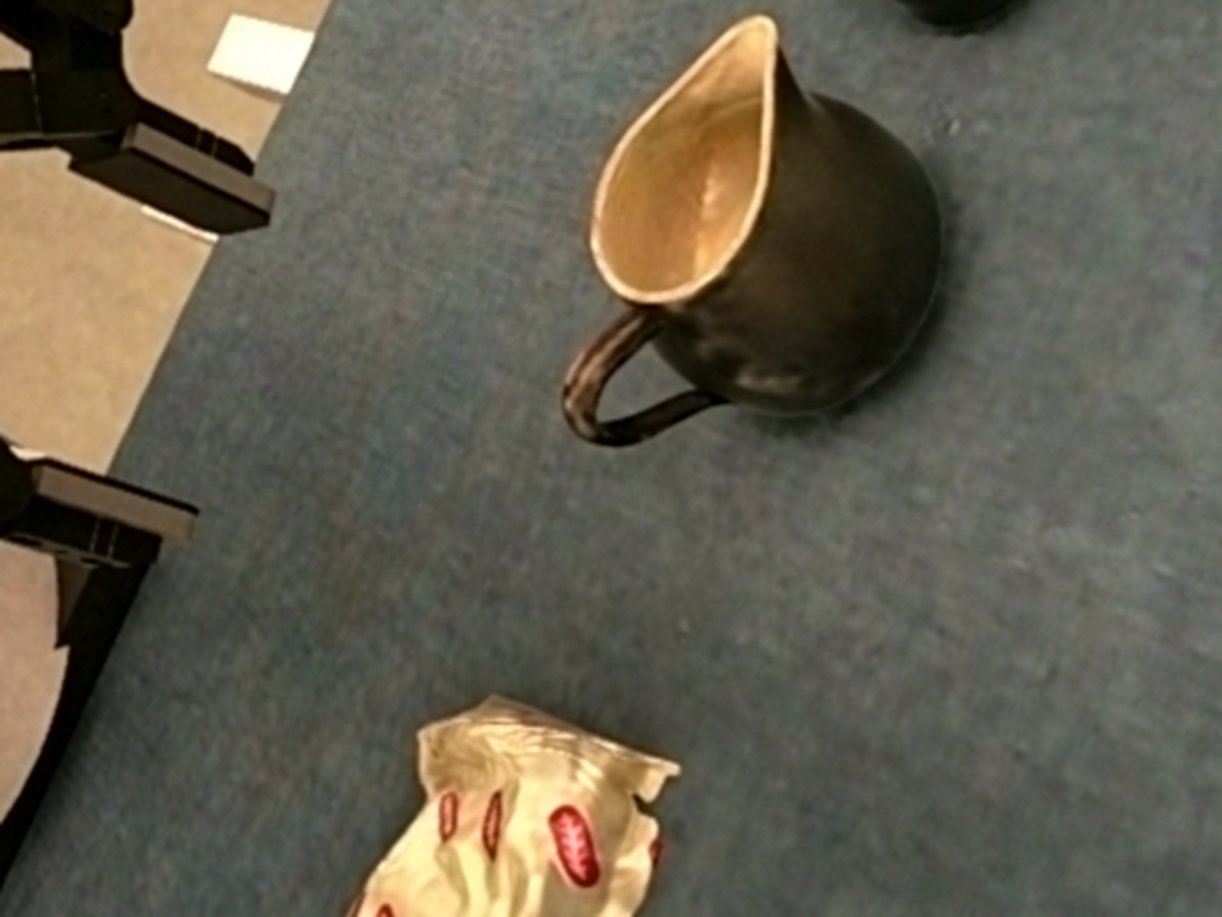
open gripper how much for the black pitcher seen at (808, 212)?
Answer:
roughly 0.116 meters
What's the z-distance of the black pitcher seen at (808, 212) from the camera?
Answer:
roughly 0.544 meters
